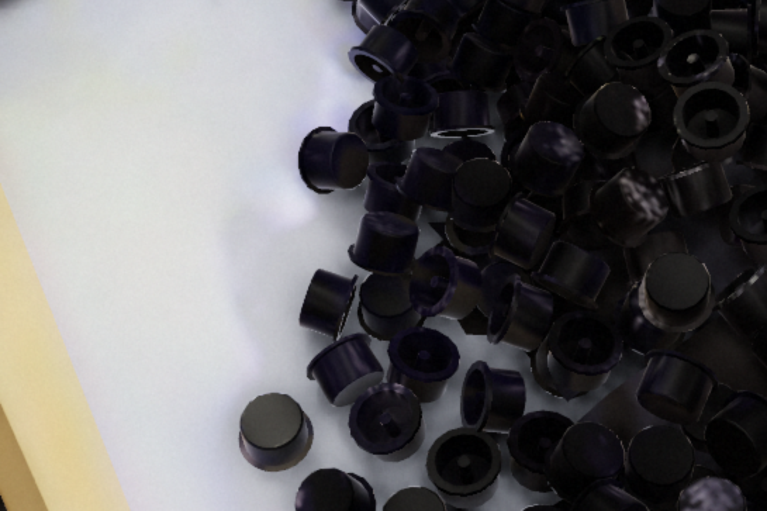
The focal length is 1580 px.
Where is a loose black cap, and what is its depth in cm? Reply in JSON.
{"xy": [261, 437], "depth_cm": 42.9}
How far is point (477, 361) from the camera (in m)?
0.437
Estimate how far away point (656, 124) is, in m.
0.455
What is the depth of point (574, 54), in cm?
47.7
